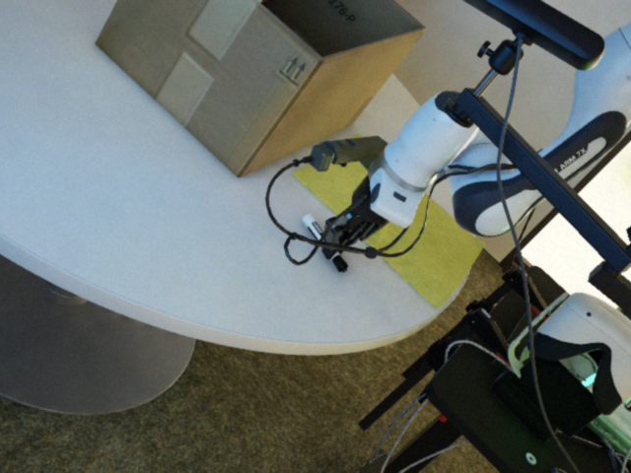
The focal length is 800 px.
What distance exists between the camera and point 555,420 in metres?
1.264

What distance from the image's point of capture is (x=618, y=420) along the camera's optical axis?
1.346 metres

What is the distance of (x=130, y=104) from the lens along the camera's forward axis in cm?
134.6

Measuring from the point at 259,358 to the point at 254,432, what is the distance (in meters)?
0.244

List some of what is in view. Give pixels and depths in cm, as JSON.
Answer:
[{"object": "headset", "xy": [619, 341], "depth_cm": 116.2}]

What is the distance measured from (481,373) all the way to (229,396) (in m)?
0.863

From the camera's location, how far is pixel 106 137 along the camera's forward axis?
49.17 inches

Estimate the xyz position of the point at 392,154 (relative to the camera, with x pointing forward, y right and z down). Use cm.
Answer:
(117.4, 11.3, -12.0)

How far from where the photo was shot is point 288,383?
2.155 m

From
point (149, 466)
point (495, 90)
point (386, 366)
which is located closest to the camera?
point (149, 466)

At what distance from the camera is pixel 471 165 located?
1.147 metres

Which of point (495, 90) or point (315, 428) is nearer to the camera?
point (315, 428)

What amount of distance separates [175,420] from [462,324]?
28.11 inches

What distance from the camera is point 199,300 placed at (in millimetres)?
1107

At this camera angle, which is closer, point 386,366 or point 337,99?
point 337,99

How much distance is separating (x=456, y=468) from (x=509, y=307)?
3.041 ft

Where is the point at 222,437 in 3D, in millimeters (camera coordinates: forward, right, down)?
(1909, -222, 477)

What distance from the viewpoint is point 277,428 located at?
79.69 inches
